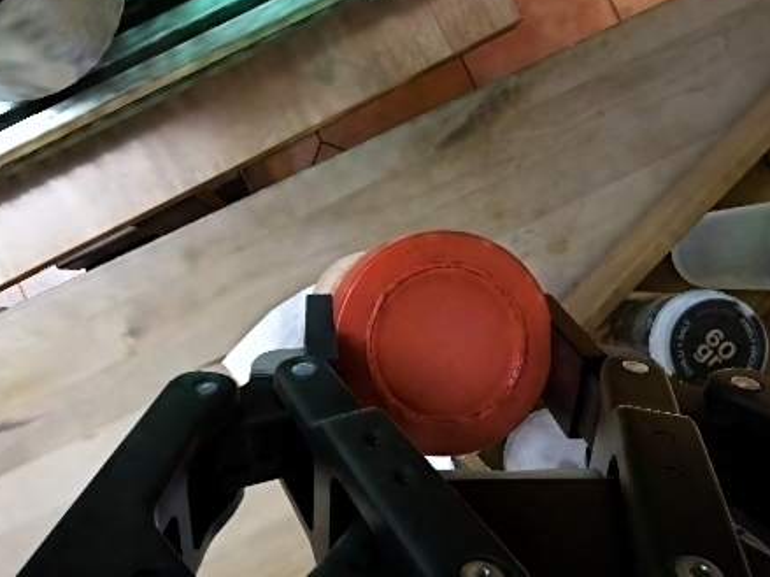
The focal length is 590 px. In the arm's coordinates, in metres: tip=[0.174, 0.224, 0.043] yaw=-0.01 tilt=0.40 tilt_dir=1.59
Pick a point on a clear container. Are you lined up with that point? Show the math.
Clear container: at (705, 255)
Where the gripper would land: (384, 306)
Gap right in the image ≈ 0.193 m
Gap up in the image ≈ 0.026 m
Image right, in the arm's axes = (cos(yaw), sin(yaw)) = (cos(-0.01), sin(-0.01)) = (1.000, -0.010)
Image up, in the arm's axes = (-sin(yaw), cos(yaw)) = (0.010, 1.000)
Move = gap right * image right + gap up * image up = 0.193 * (1.000, -0.010) + 0.026 * (0.010, 1.000) = (0.193, 0.024) m
New position = tip + move = (0.174, 0.224) + (0.193, 0.024) = (0.367, 0.248) m
Length of the move = sqrt(0.193^2 + 0.024^2) = 0.194 m
Lined up (within 0.02 m)? 0.194 >= 0.02, so no
